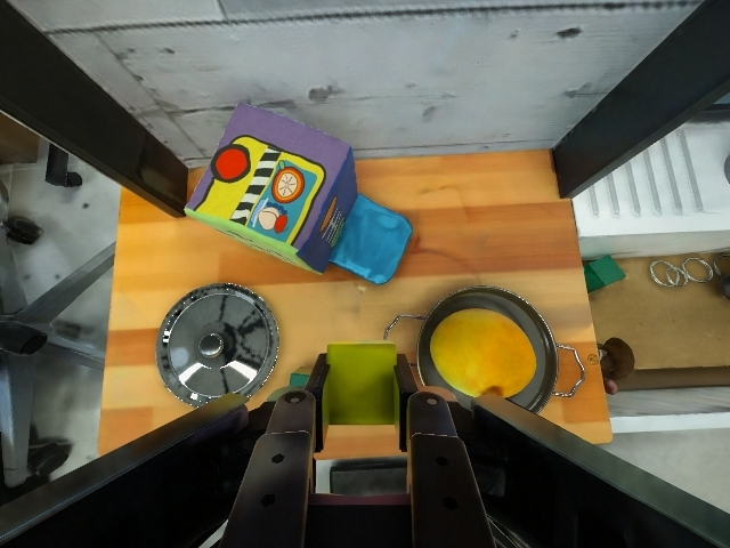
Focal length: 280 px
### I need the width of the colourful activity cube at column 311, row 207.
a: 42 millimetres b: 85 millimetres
b: 85 millimetres

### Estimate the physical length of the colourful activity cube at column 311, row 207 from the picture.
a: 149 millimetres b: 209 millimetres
a: 149 millimetres

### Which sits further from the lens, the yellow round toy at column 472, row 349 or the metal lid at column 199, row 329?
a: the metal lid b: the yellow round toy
a: the metal lid

